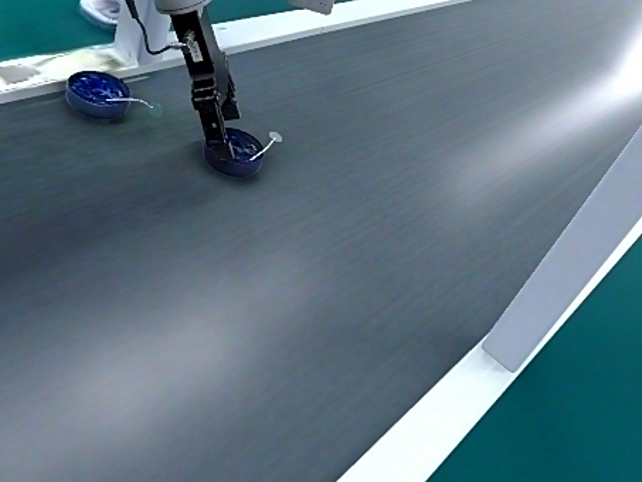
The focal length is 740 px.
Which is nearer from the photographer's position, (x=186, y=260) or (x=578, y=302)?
(x=186, y=260)

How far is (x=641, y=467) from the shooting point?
663mm

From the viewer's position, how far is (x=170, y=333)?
61.0cm

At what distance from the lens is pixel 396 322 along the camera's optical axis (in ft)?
2.33

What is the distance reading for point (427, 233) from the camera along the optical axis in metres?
0.84

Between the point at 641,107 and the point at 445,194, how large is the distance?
0.68 m

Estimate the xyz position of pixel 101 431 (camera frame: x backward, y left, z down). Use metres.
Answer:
(-0.525, 0.155, 0.135)

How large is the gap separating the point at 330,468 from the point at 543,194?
57.9 cm

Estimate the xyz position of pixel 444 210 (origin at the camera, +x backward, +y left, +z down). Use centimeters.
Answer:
(-88.7, -14.9, -3.7)

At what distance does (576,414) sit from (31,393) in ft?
1.56

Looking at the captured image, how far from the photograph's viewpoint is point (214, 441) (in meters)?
0.55

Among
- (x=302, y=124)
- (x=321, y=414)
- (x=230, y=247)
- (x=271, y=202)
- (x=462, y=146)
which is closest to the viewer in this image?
(x=321, y=414)

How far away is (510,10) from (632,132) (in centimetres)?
41.4

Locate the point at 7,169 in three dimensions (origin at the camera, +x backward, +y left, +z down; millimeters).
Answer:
(-689, 286, -65)

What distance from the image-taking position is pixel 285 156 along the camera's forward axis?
0.86 metres

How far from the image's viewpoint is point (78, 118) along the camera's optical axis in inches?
30.68

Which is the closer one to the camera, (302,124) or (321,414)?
(321,414)

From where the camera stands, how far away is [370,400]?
0.63 m

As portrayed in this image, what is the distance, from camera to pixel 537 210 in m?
0.96

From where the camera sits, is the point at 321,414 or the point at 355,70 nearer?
the point at 321,414

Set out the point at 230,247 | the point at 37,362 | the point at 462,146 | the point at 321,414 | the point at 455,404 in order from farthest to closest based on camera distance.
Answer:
the point at 462,146
the point at 230,247
the point at 455,404
the point at 321,414
the point at 37,362

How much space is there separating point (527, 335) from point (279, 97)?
18.16 inches

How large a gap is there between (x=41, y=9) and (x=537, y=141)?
0.71 m
